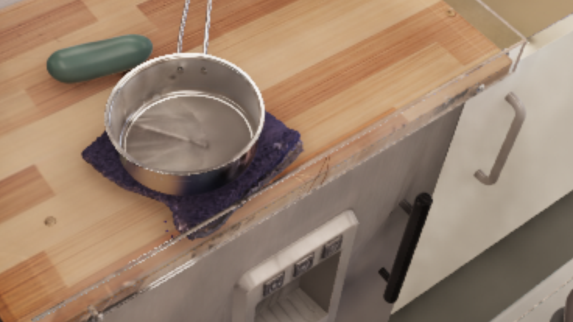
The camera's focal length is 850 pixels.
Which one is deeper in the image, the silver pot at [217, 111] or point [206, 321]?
point [206, 321]
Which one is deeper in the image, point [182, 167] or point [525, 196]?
point [525, 196]
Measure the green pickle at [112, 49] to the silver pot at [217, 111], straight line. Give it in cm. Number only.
8.5
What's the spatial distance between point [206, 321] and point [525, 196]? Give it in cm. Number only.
54.0
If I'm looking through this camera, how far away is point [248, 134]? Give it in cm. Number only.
54.3
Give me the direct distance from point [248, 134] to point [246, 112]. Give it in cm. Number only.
1.7
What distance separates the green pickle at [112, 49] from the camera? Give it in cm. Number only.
57.2
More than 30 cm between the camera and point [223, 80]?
yes
